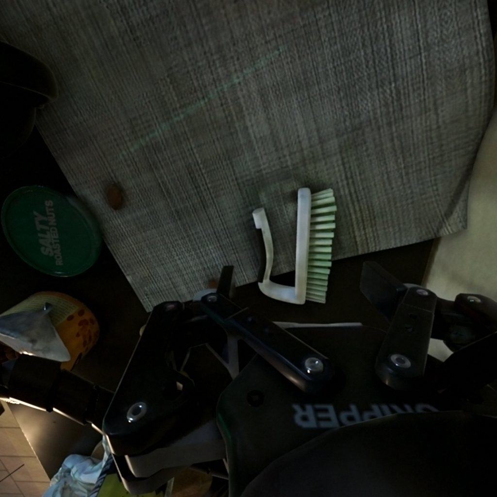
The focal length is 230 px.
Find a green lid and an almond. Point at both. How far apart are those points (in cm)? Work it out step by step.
Green lid: pixel (50, 210), depth: about 20.6 cm
Almond: pixel (114, 198), depth: about 20.0 cm
Gap in the image plane: about 6.1 cm
Depth gap = 20.6 - 20.0 = 0.6 cm
Total distance = sqrt(gap in the image plane^2 + depth gap^2) = sqrt(6.1^2 + 0.6^2) = 6.1 cm
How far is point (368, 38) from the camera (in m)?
0.163
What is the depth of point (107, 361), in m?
0.282
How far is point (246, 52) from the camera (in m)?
0.168
